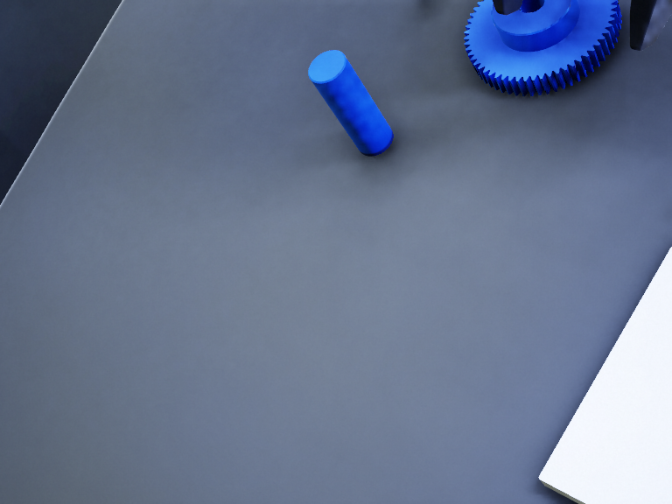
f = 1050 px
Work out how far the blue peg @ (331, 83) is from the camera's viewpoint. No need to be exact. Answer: 16 in from the camera.
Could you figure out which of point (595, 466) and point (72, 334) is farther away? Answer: The more distant is point (72, 334).
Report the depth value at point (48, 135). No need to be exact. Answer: Its depth is about 21 in.
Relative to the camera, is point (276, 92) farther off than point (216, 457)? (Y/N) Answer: Y
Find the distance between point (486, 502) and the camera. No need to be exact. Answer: Estimated at 13 in.
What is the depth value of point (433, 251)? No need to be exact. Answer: Maybe 16 in.
